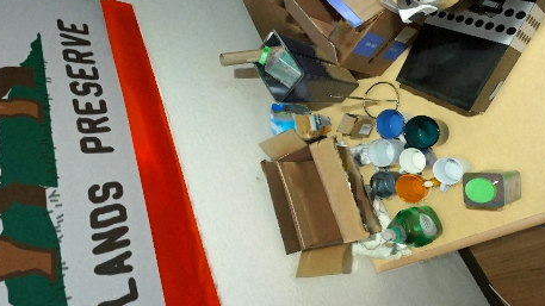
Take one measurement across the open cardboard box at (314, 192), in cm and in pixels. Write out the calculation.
Real size ≈ 40.5 cm
Edge pixels: (288, 128), (343, 262)
Size in pixels = √((343 - 288)² + (262 - 128)²) = 145 px
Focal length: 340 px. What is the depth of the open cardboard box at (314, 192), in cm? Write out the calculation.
Distance = focal length × real size / size in pixels = 340 × 40.5 / 145 = 95.0 cm
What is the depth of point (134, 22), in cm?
121.8
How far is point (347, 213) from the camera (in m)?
0.929
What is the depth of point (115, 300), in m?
0.698
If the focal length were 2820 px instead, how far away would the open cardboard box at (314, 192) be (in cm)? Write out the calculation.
Distance = focal length × real size / size in pixels = 2820 × 40.5 / 145 = 787.7 cm
